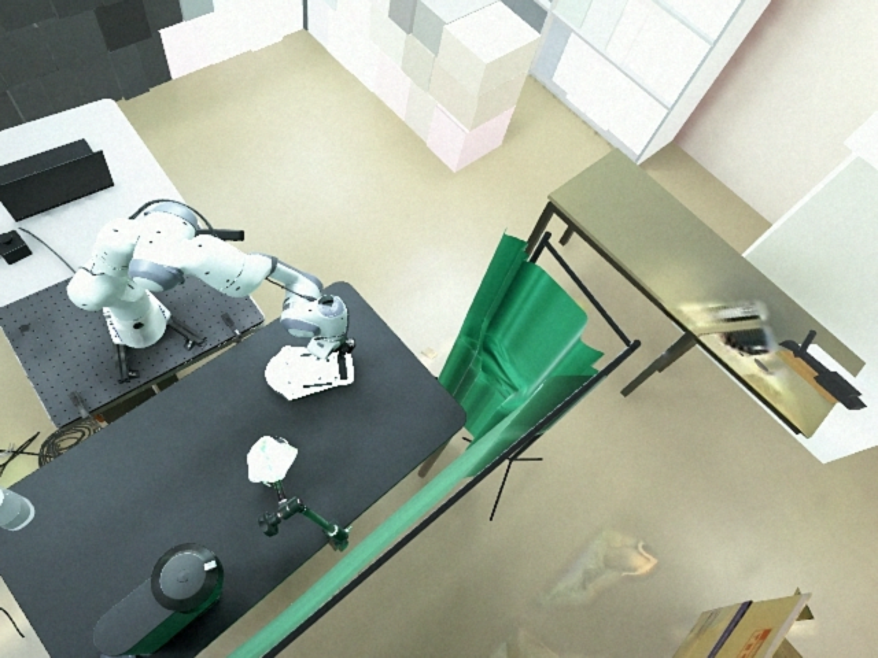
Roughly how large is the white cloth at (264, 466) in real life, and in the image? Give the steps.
Real size ≈ 13.1 cm
Endpoints: (256, 482), (279, 442)
Size in the image = sqrt((279 - 256)^2 + (482 - 442)^2) = 46 px
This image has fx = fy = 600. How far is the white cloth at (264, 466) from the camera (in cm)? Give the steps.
Distance = focal length * real size / size in the image = 600 * 13.1 / 46 = 170.9 cm
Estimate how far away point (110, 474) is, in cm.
174.3
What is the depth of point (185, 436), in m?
1.830
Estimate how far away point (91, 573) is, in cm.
162.2
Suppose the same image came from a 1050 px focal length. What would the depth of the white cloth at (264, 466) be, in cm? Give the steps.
Distance = focal length * real size / size in the image = 1050 * 13.1 / 46 = 299.0 cm
